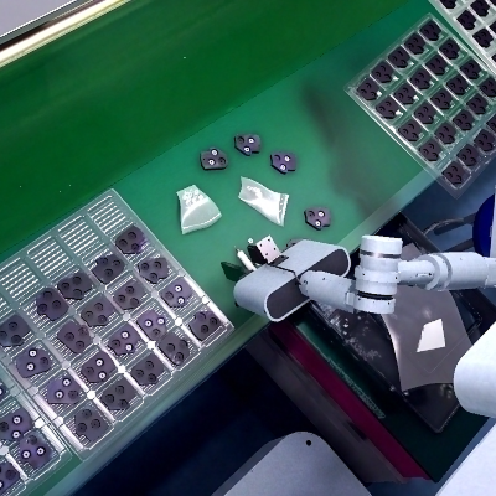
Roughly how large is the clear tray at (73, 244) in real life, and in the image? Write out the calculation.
Physical size ~ 30.4 cm
Opposite edges: (15, 381), (169, 251)
Apparent size = sqrt((169 - 15)**2 + (381 - 251)**2) = 202 px
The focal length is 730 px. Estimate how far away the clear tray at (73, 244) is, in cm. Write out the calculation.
Depth = focal length * physical size / apparent size = 730 * 30.4 / 202 = 109.9 cm
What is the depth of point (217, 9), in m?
1.382
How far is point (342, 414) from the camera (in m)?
1.493
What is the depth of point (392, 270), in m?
0.892
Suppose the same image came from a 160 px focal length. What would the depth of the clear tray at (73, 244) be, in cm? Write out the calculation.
Depth = focal length * physical size / apparent size = 160 * 30.4 / 202 = 24.1 cm
